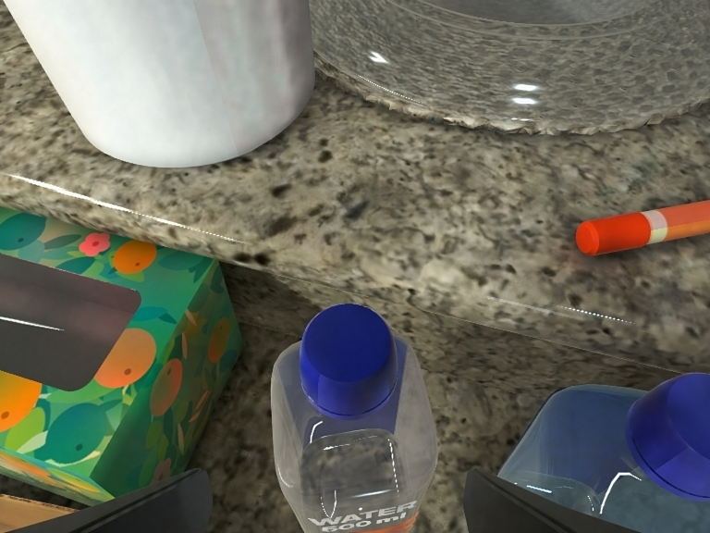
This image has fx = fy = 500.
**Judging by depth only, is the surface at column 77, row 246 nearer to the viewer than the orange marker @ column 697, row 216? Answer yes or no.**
no

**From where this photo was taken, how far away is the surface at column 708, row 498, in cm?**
13.5 centimeters

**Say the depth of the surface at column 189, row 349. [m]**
0.264 meters

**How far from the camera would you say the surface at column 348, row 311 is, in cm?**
15.0 centimeters

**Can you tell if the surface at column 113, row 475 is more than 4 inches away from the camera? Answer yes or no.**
yes

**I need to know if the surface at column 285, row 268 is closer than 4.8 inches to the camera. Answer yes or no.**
no

